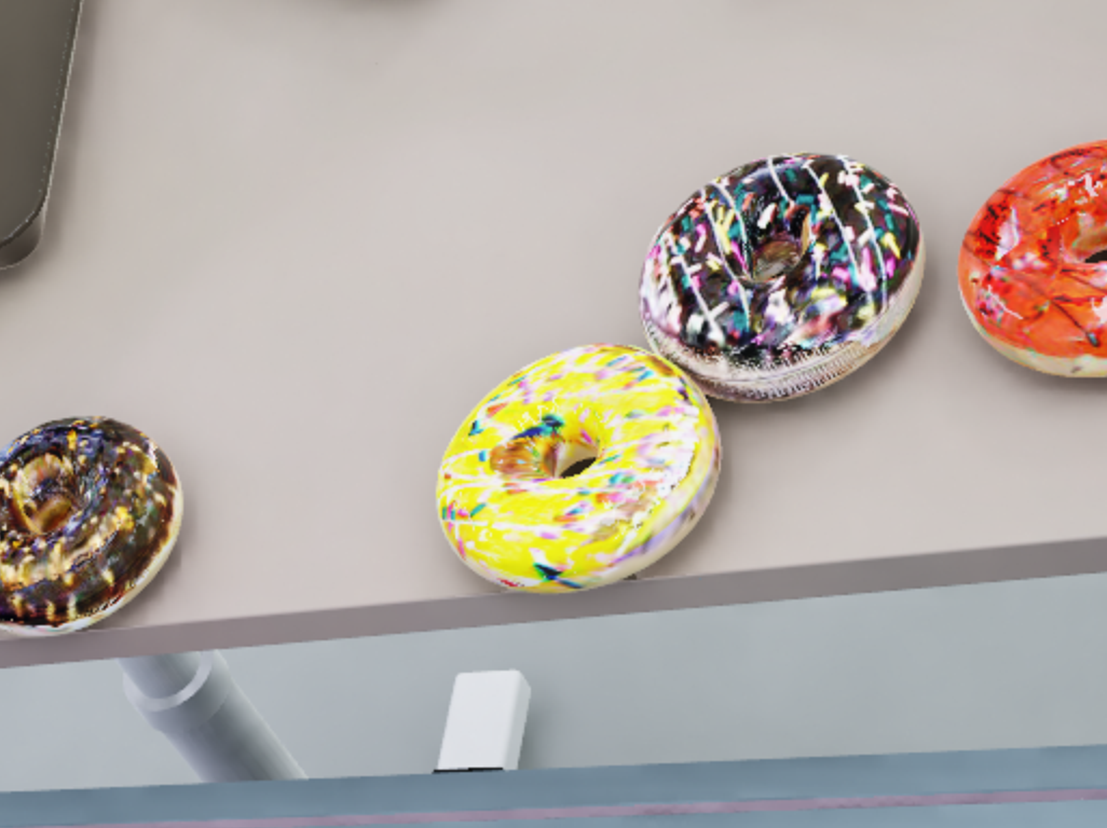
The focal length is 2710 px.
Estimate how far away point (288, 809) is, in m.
1.100
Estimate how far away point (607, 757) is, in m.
1.998
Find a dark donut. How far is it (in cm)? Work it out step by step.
Location: (855, 290)
Edges: (649, 342), (914, 210)
Apparent size = √((914 − 649)² + (342 − 210)²) = 296 px
Physical size ≈ 10.0 cm
Depth = focal length × physical size / apparent size = 2710 × 10.0 / 296 = 91.6 cm
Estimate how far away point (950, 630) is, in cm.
193.6
